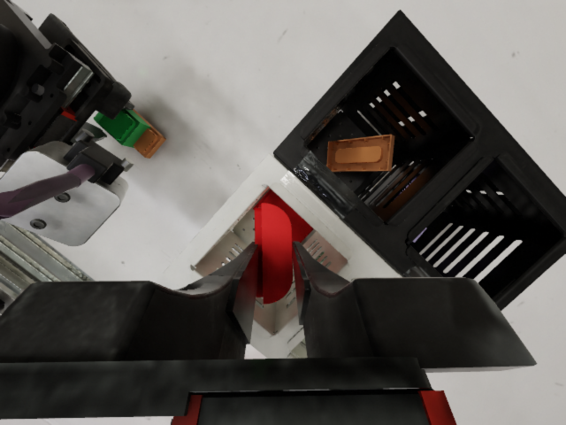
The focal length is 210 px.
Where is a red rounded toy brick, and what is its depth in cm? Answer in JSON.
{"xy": [278, 251], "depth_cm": 13.4}
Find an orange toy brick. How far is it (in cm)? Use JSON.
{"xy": [151, 135], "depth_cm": 24.0}
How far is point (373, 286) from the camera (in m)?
0.033
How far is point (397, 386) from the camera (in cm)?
2.4
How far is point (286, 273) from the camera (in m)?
0.134
